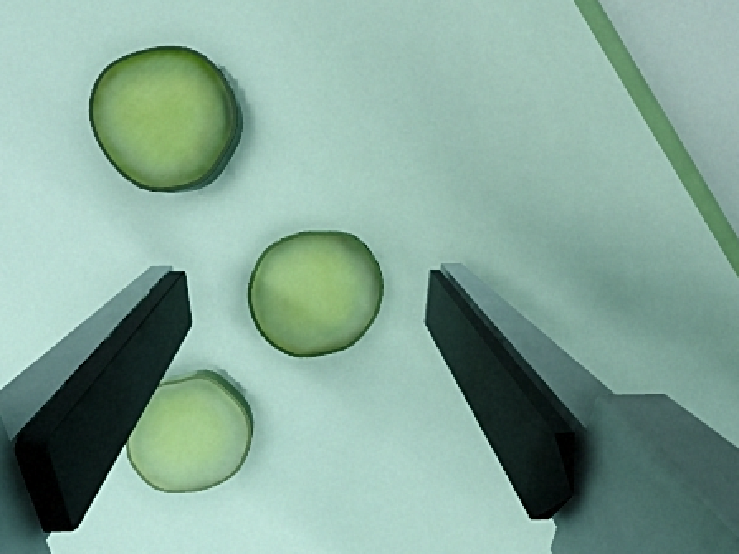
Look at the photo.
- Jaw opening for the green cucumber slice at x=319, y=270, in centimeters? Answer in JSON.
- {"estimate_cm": 3.3}
